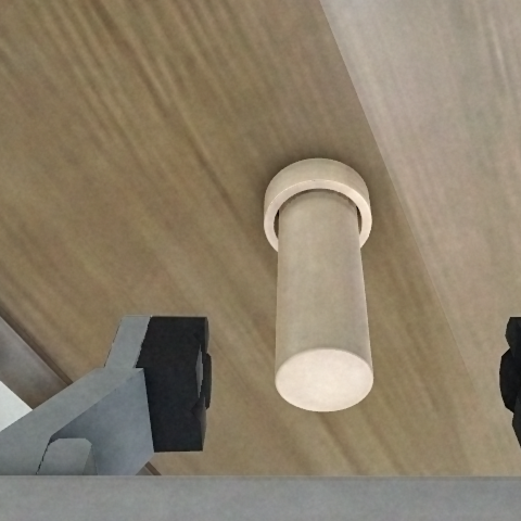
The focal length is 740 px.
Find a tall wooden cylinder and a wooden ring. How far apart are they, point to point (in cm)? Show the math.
Tall wooden cylinder: pixel (305, 366), depth ≈ 21.5 cm
Wooden ring: pixel (299, 170), depth ≈ 26.9 cm
Difference in the image plane ≈ 6.3 cm
Depth difference = 26.9 - 21.5 = 5.4 cm
Straight-line distance = √(difference in the image plane² + depth difference²) = √(6.3² + 5.4²) = 8.3 cm
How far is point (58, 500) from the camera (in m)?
0.080
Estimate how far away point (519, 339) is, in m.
0.126
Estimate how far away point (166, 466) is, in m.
0.403
